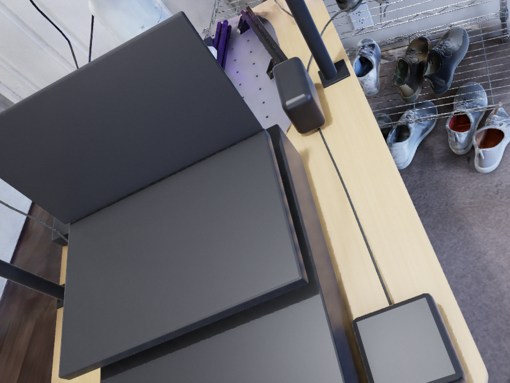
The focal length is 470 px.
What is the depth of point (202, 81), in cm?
63.2
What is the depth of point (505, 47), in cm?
175.5
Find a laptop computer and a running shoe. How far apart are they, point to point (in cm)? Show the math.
Laptop computer: at (148, 216), depth: about 71.6 cm
Running shoe: at (488, 152), depth: about 148.3 cm
Offset across the image: about 84.0 cm
Depth offset = 148.3 - 71.6 = 76.7 cm
Straight-line distance = sqrt(offset across the image^2 + depth offset^2) = sqrt(84.0^2 + 76.7^2) = 113.7 cm
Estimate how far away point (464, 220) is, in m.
1.501
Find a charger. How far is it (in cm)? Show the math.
Position in the image: (300, 104)
Opposite edges: (286, 60), (309, 131)
Apparent size = sqrt((309 - 286)^2 + (131 - 60)^2) = 75 px
Actual size: about 13.1 cm
Depth = focal length * actual size / apparent size = 470 * 13.1 / 75 = 82.1 cm
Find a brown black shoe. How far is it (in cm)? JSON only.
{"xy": [411, 60], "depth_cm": 158.9}
